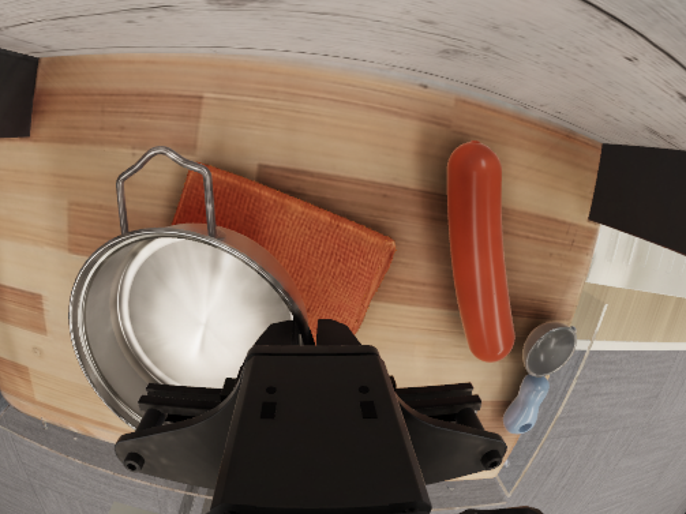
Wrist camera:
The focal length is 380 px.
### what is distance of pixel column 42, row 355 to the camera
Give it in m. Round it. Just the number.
0.19

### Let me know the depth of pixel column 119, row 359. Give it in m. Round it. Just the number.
0.15

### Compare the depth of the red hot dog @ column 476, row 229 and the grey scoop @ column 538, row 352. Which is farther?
grey scoop

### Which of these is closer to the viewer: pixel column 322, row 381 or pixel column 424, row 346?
pixel column 322, row 381

